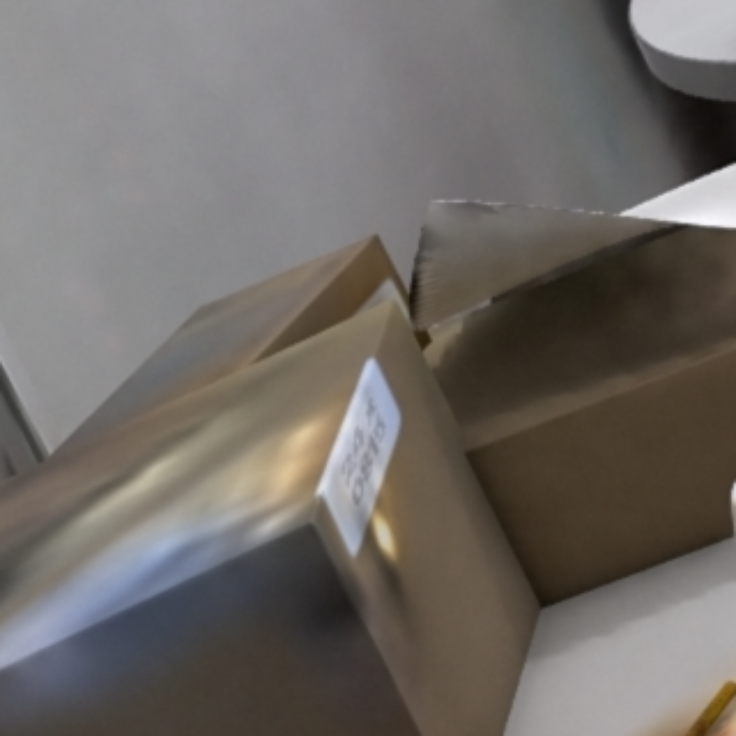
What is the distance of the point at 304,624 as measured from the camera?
1.71m

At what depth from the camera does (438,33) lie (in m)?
3.23

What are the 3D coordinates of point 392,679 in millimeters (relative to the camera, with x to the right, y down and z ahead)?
(9, 114, 1714)

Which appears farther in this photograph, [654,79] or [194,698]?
[654,79]

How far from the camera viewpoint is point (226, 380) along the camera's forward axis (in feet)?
6.28

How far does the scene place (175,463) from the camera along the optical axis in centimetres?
184.5

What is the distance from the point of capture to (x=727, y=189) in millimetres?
2009

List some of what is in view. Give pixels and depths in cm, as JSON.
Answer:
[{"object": "brown parcel", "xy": [192, 606], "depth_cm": 171.2}]

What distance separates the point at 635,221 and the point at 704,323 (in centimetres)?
6.1

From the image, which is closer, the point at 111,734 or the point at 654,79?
the point at 111,734

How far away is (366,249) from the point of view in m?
2.04

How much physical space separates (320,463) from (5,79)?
2.248 feet

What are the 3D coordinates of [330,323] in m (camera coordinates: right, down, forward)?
(-0.016, -0.019, 2.007)

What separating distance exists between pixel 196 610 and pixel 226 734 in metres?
0.05

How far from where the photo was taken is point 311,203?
2804 millimetres

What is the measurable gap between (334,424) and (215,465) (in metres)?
0.06

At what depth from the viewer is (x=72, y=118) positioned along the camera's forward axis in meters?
2.46
